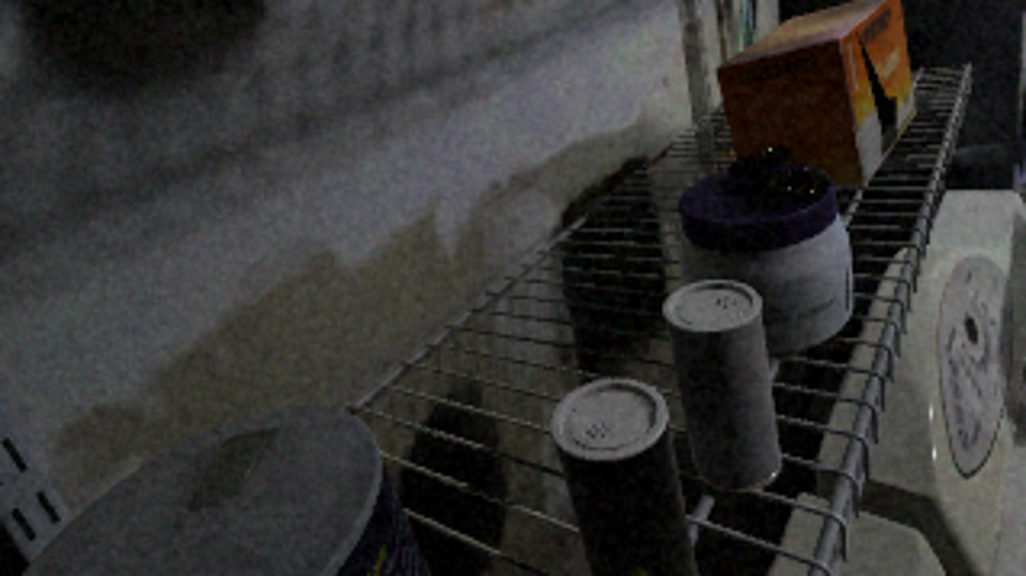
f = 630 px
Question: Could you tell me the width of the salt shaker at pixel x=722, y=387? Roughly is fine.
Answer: ~4 centimetres.

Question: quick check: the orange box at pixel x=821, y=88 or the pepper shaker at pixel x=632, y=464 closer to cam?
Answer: The pepper shaker.

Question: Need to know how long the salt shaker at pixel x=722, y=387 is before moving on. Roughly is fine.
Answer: ~10 centimetres.

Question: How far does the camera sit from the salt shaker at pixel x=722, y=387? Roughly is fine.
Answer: ~27 centimetres.

